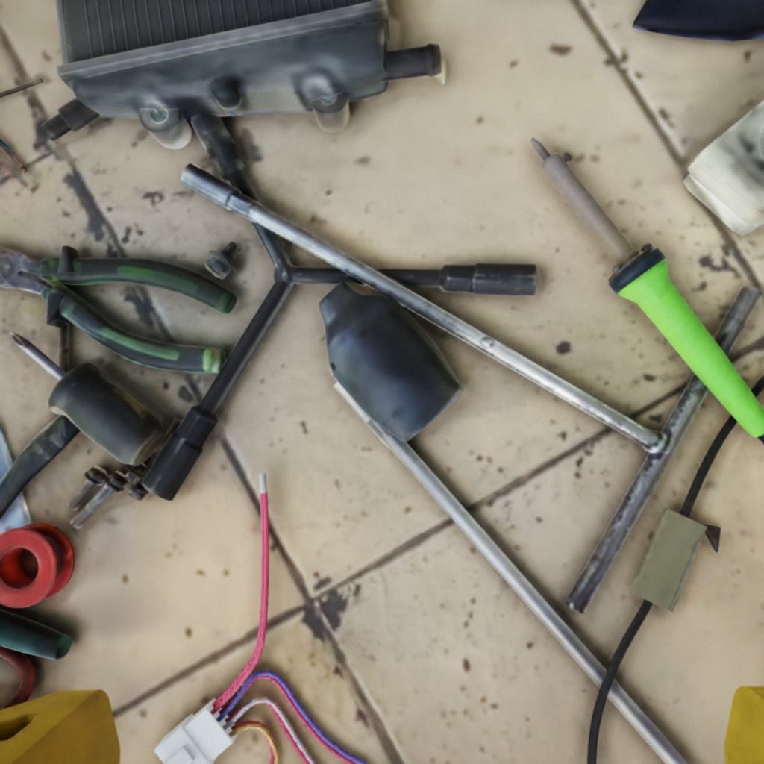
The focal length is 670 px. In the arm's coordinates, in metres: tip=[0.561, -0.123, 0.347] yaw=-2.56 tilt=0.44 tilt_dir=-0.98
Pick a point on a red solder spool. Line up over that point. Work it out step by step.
Red solder spool: at (46, 548)
Where the gripper would land: (412, 503)
Error right in the image: about -0.193 m
Error up in the image: about -0.018 m
Image right, in the arm's axes = (cos(yaw), sin(yaw)) = (cos(-2.56), sin(-2.56)) = (-0.836, -0.549)
Image up, in the arm's axes = (-sin(yaw), cos(yaw)) = (0.549, -0.836)
Move = error right * image right + error up * image up = -0.193 * (-0.836, -0.549) + (-0.018) * (0.549, -0.836) = (0.151, 0.121) m
Target = tip + move = (0.561, -0.123) + (0.151, 0.121) = (0.712, -0.002) m
Distance to move = sqrt(0.151^2 + 0.121^2) = 0.193 m
Lined up to begin with (within 0.02 m)? 0.193 >= 0.02, so no
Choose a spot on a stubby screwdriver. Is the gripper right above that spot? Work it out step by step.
Stubby screwdriver: at (107, 419)
Where the gripper would land: (412, 503)
Error right in the image: about -0.157 m
Error up in the image: about 0.048 m
Image right, in the arm's axes = (cos(yaw), sin(yaw)) = (cos(-2.56), sin(-2.56)) = (-0.836, -0.549)
Image up, in the arm's axes = (-sin(yaw), cos(yaw)) = (0.549, -0.836)
Move = error right * image right + error up * image up = -0.157 * (-0.836, -0.549) + 0.048 * (0.549, -0.836) = (0.158, 0.046) m
Target = tip + move = (0.561, -0.123) + (0.158, 0.046) = (0.719, -0.077) m
Distance to move = sqrt(0.158^2 + 0.046^2) = 0.165 m
Lined up (within 0.02 m)? 0.165 >= 0.02, so no
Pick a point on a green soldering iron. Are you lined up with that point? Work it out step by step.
Green soldering iron: at (633, 280)
Where the gripper would land: (412, 503)
Error right in the image: about 0.116 m
Error up in the image: about 0.114 m
Image right, in the arm's axes = (cos(yaw), sin(yaw)) = (cos(-2.56), sin(-2.56)) = (-0.836, -0.549)
Image up, in the arm's axes = (-sin(yaw), cos(yaw)) = (0.549, -0.836)
Move = error right * image right + error up * image up = 0.116 * (-0.836, -0.549) + 0.114 * (0.549, -0.836) = (-0.034, -0.159) m
Target = tip + move = (0.561, -0.123) + (-0.034, -0.159) = (0.527, -0.282) m
Distance to move = sqrt((-0.034)^2 + (-0.159)^2) = 0.163 m
Lined up (within 0.02 m)? 0.163 >= 0.02, so no
